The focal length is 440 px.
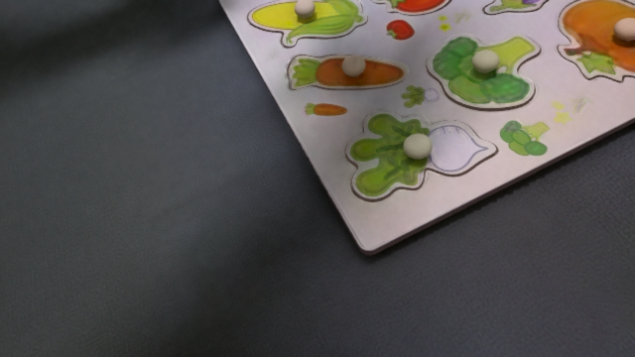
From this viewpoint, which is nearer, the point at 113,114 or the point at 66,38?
the point at 113,114

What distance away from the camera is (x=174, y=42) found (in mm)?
322

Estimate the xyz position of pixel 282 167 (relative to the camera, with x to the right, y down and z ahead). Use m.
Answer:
(-0.020, -0.006, 0.246)

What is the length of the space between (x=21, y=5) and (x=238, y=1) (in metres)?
0.213

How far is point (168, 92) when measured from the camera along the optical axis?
0.965 feet

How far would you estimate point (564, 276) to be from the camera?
190 mm

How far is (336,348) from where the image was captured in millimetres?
189

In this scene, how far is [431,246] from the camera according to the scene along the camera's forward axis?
207mm

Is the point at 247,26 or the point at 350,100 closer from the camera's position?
the point at 350,100

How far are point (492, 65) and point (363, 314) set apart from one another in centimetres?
14.9

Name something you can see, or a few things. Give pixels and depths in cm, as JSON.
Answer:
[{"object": "white vegetable puzzle board", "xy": [560, 116], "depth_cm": 22.2}]

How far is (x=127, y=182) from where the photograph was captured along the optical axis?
0.258 metres

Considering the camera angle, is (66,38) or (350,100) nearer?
(350,100)

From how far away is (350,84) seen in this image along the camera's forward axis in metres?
0.260

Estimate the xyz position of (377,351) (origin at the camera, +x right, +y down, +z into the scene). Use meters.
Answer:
(0.025, 0.073, 0.186)

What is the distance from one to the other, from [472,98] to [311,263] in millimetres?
124

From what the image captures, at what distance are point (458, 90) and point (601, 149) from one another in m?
0.076

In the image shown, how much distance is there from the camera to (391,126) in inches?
9.36
